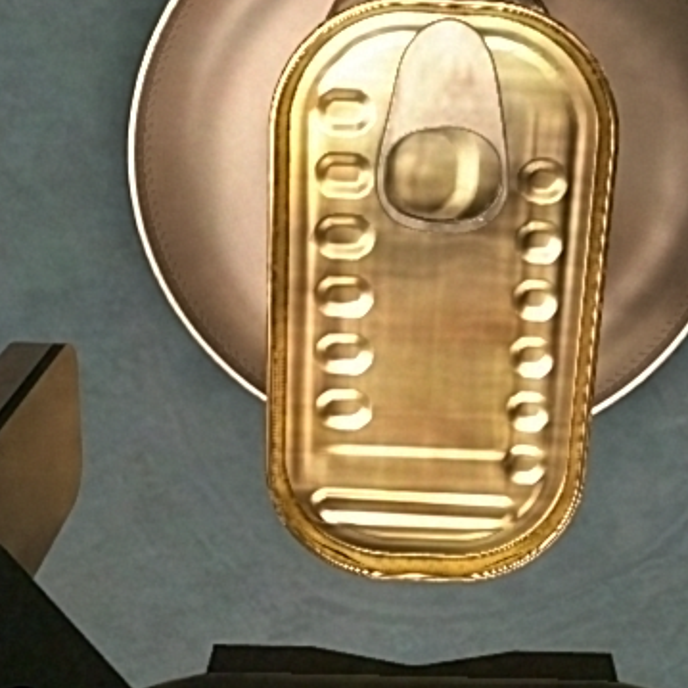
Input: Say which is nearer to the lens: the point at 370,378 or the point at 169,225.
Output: the point at 370,378
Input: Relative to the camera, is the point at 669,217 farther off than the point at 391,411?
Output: yes
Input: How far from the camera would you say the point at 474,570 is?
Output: around 202 mm
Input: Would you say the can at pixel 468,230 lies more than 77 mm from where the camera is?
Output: yes
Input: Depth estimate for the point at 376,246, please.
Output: around 184 mm
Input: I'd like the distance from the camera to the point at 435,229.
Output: around 180 mm
